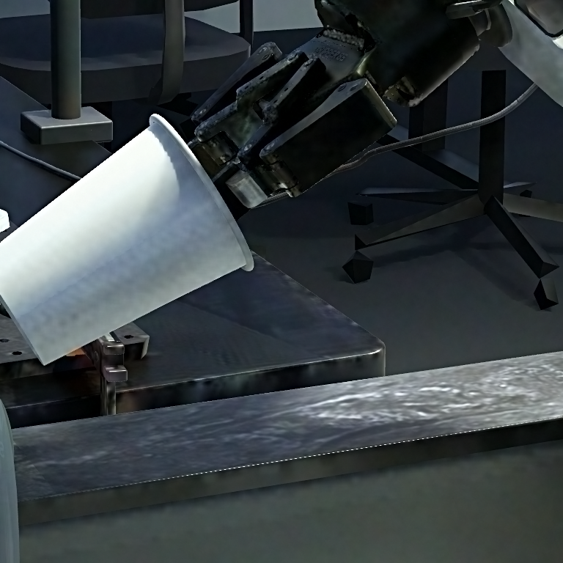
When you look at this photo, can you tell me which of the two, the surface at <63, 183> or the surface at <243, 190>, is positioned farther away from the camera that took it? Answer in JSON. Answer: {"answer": "surface at <63, 183>"}
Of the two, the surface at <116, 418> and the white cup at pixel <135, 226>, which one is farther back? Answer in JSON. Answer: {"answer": "surface at <116, 418>"}
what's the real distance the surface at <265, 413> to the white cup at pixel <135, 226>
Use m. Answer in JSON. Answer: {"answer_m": 0.197}
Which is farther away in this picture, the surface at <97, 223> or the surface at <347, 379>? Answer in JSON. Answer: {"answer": "surface at <347, 379>"}
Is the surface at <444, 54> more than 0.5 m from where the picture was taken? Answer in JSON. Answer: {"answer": true}
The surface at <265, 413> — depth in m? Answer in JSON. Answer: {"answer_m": 1.118}
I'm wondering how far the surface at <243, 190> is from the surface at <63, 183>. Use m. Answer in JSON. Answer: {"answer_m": 0.798}
